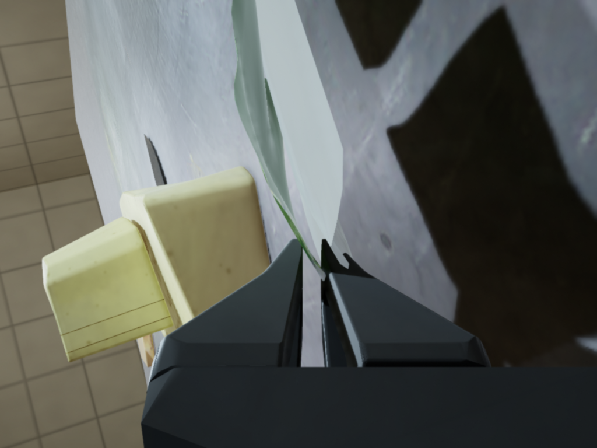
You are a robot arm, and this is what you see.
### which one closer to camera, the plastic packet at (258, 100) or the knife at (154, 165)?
The plastic packet

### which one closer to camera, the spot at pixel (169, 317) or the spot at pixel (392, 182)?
The spot at pixel (392, 182)

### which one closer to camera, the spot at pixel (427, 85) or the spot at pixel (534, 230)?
The spot at pixel (534, 230)

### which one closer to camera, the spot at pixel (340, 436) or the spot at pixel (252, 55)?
The spot at pixel (340, 436)

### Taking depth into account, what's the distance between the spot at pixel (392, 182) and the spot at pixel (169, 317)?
22.0 centimetres

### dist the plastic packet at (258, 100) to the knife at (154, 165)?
46.8 centimetres

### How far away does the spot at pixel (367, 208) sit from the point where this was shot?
22.7 centimetres

